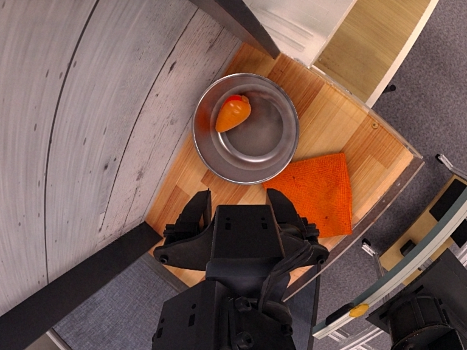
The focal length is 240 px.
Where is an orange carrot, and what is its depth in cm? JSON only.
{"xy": [231, 107], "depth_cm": 25.8}
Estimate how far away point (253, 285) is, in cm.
7.9
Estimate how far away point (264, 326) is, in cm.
6.5
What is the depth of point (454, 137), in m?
0.631
